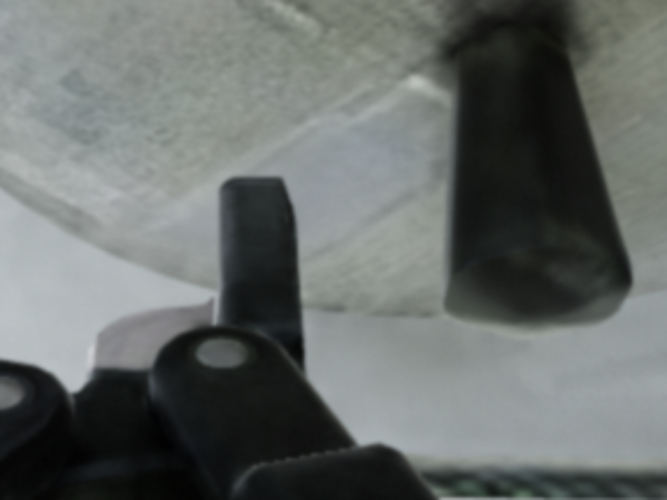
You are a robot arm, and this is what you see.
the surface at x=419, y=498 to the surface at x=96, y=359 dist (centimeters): 4.3
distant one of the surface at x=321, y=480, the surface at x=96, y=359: surface at x=96, y=359
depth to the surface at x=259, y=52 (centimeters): 17.5
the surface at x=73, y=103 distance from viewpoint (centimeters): 18.4
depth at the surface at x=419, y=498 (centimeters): 9.7
